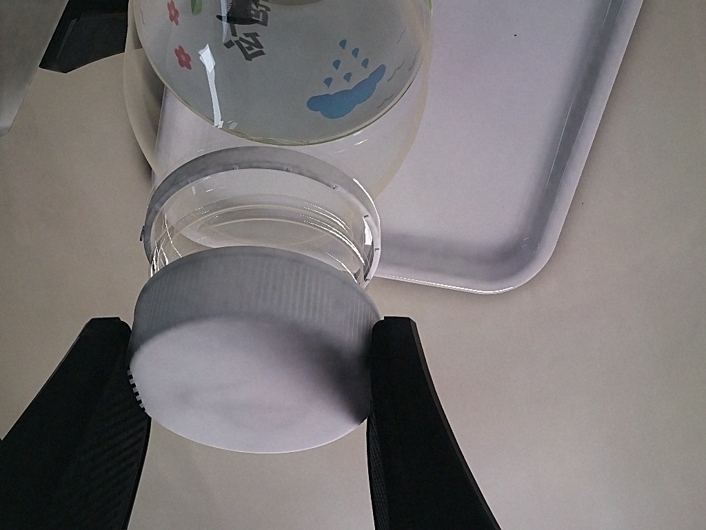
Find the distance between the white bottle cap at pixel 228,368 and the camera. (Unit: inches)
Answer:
approximately 4.3 inches
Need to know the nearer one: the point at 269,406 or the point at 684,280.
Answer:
the point at 269,406
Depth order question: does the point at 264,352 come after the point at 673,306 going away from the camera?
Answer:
no
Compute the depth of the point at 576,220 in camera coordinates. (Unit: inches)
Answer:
approximately 14.9 inches
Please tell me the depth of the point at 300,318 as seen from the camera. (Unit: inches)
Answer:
approximately 4.0 inches
